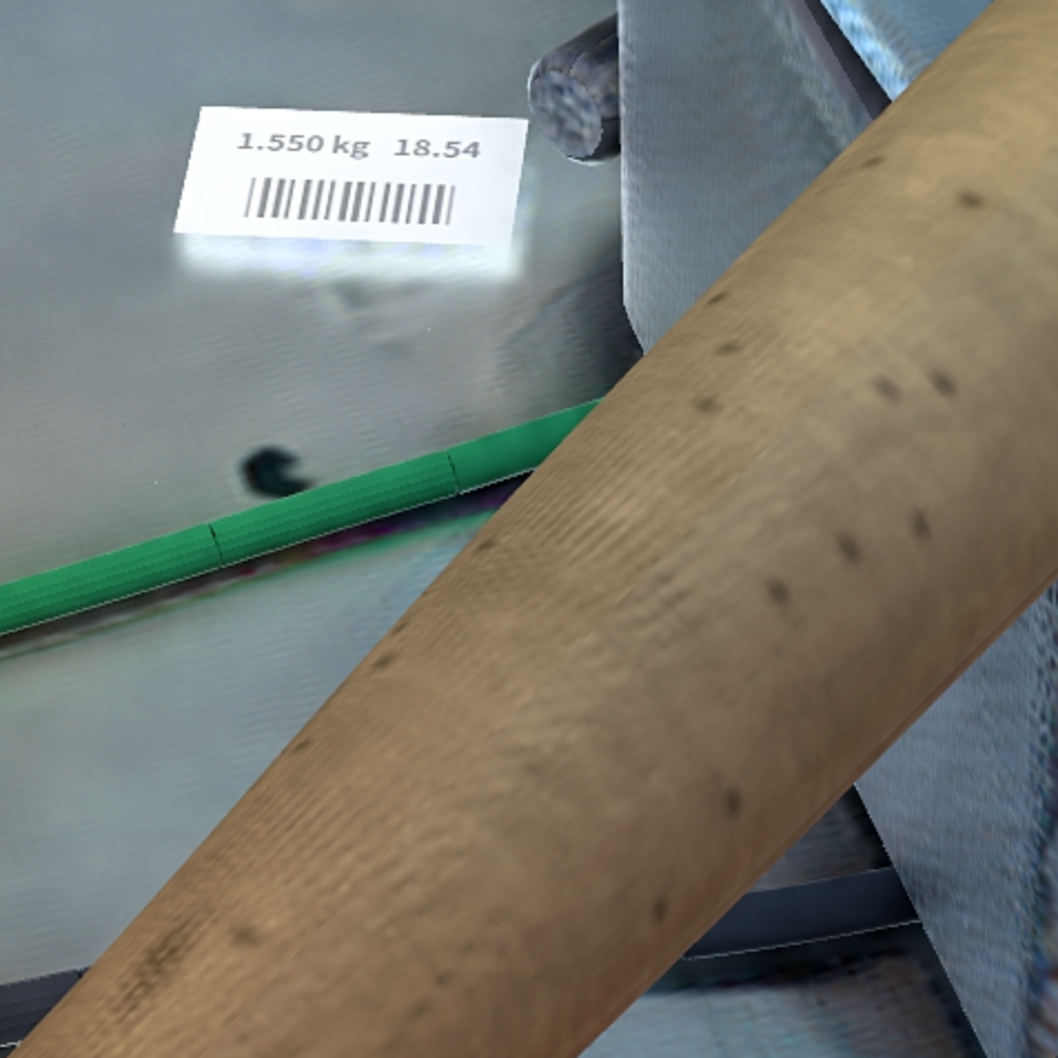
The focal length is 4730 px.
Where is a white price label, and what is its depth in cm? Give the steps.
Position in the image: (234, 180)
Edges: (188, 169), (518, 182)
Span in the image = √((518 − 188)² + (182 − 169)²) = 330 px
True span ≈ 5.6 cm
Depth = focal length × true span / span in the image = 4730 × 5.6 / 330 = 80.3 cm
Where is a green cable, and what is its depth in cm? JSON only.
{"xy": [251, 540], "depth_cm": 72.5}
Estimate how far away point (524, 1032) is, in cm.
44.3
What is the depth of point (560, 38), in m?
0.83
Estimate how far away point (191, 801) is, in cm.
69.4
